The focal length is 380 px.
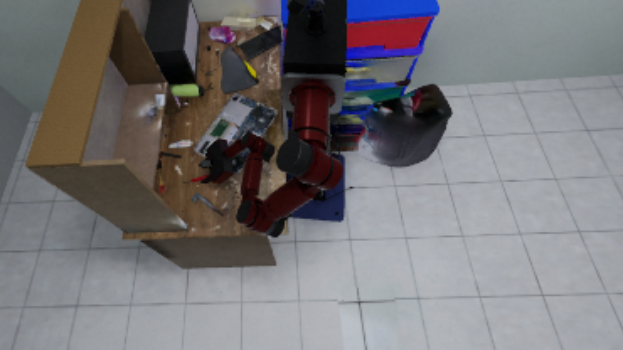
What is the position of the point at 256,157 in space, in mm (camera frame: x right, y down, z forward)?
(-203, -81, 1294)

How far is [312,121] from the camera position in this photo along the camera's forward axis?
105.2 cm

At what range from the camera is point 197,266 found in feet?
6.898

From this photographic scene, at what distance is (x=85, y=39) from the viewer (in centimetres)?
98.2

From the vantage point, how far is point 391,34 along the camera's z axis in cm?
153.3

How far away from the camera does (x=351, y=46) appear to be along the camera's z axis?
157.2cm

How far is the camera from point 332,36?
3.601 ft

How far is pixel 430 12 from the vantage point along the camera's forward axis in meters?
1.424

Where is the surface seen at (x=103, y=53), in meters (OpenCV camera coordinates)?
(-0.601, -0.359, 0.965)

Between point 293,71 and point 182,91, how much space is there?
0.759 meters

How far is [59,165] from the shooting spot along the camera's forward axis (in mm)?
842

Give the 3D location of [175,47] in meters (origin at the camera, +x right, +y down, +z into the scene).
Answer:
(-0.585, -0.557, 1.471)

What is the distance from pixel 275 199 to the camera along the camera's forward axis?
1163 mm
